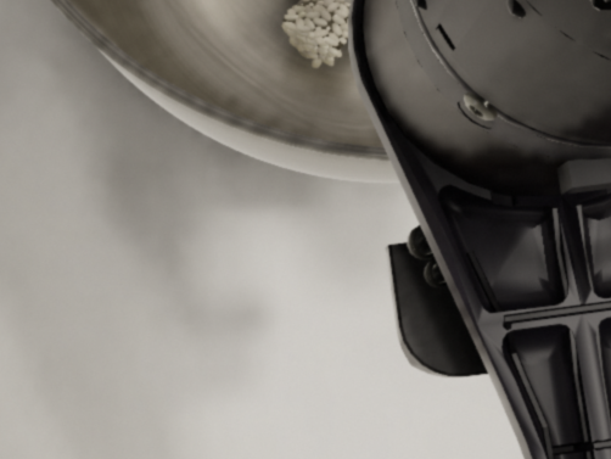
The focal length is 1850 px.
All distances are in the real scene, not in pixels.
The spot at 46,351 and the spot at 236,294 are 54 mm apart.
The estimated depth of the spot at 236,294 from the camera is 512 mm.
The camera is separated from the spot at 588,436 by 303 mm.
